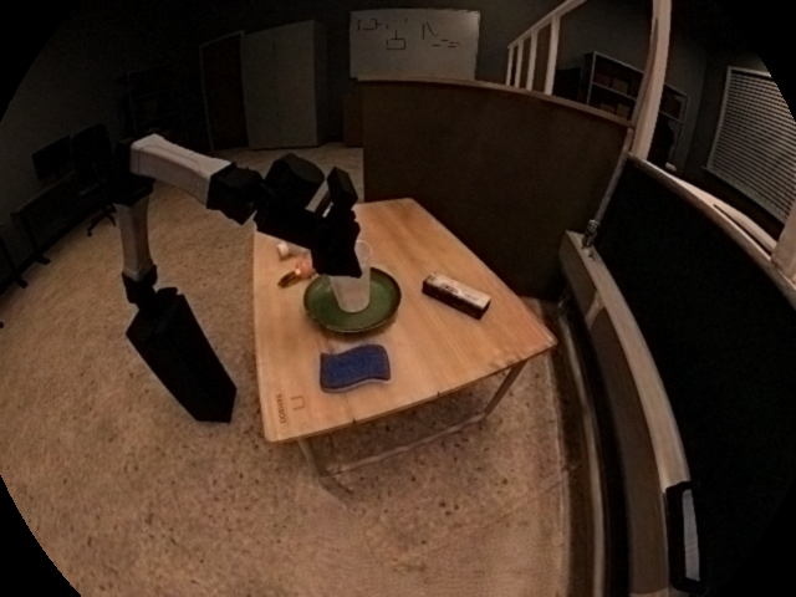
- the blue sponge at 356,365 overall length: 118 millimeters
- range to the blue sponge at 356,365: 493 millimeters
